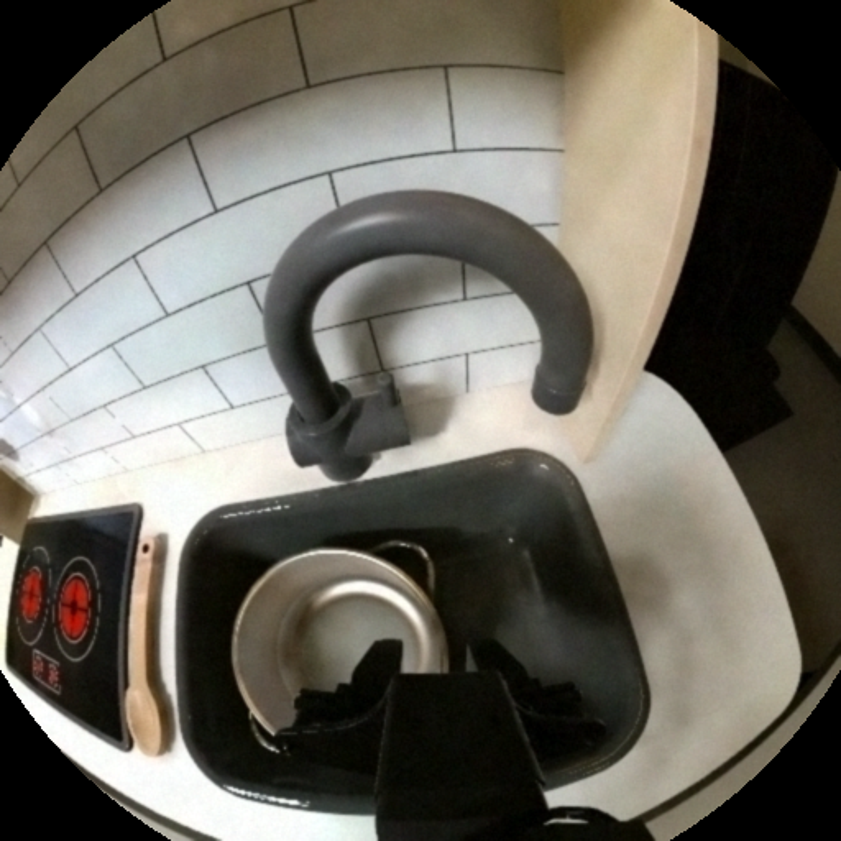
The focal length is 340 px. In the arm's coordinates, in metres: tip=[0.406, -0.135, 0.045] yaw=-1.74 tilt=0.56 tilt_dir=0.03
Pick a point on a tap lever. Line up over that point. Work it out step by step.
Tap lever: at (396, 414)
Going straight down, the gripper lands at: (441, 652)
Offset right in the image ~ -0.012 m
Offset up in the image ~ 0.108 m
Image right, in the arm's axes = (cos(yaw), sin(yaw)) = (cos(-1.74), sin(-1.74)) = (-0.168, -0.986)
Image up, in the arm's axes = (-sin(yaw), cos(yaw)) = (0.986, -0.168)
Move = offset right * image right + offset up * image up = -0.012 * (-0.168, -0.986) + 0.108 * (0.986, -0.168) = (0.109, -0.006) m
Goal = tip + move = (0.406, -0.135) + (0.109, -0.006) = (0.515, -0.141) m
Length of the move = sqrt(0.109**2 + (-0.006)**2) = 0.109 m
Lined up before moving (within 0.02 m)? 0.109 >= 0.02, so no
